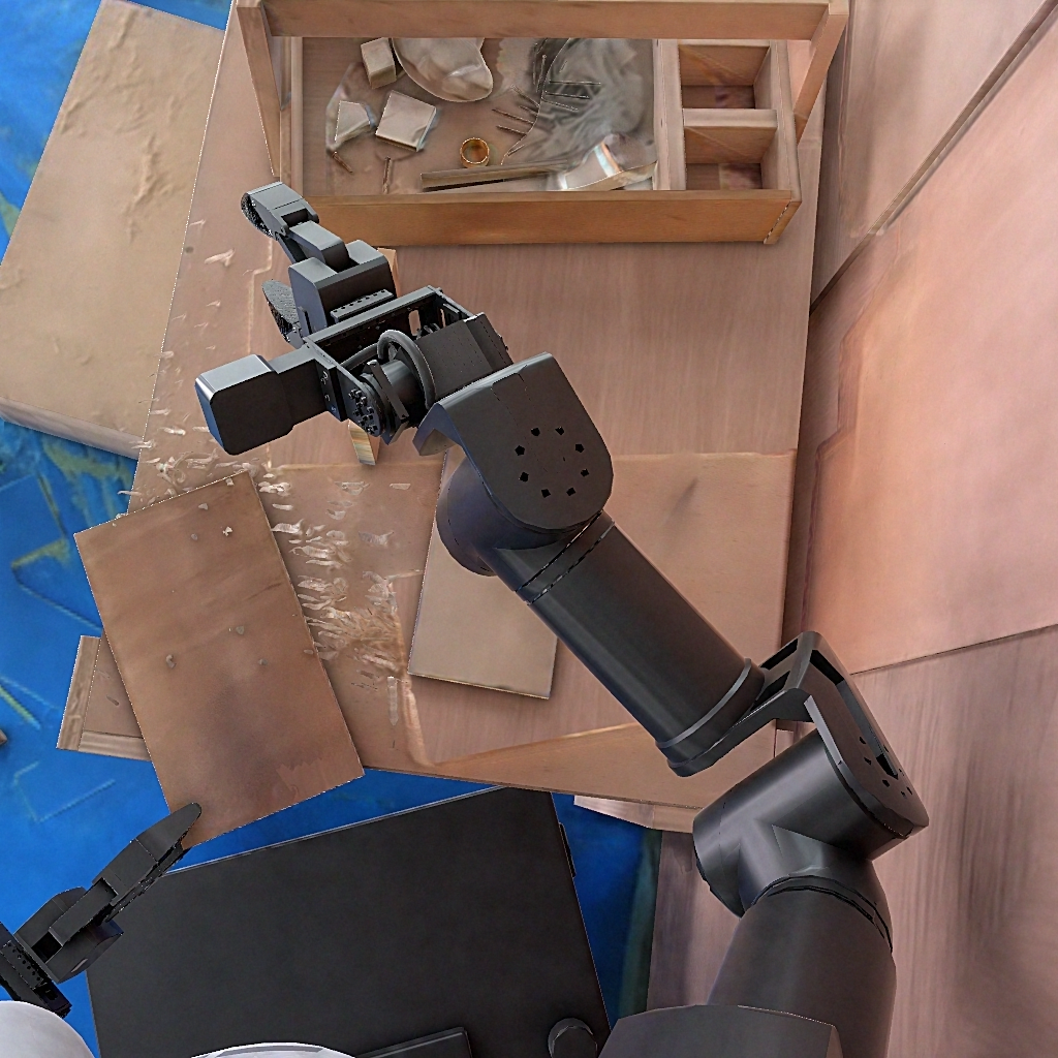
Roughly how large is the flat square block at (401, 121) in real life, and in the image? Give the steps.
Physical size ≈ 4.6 cm
Endpoints: (383, 114), (427, 131)
Size in pixels = sqrt((427 - 383)^2 + (131 - 114)^2) = 47 px
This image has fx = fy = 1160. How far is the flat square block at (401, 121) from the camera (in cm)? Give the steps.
Depth = focal length * physical size / size in pixels = 1160 * 4.6 / 47 = 113.5 cm
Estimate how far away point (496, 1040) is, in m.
1.355
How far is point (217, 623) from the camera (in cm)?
101.9
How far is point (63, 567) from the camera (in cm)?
173.3
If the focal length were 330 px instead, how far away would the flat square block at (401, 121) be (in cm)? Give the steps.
Depth = focal length * physical size / size in pixels = 330 * 4.6 / 47 = 32.3 cm
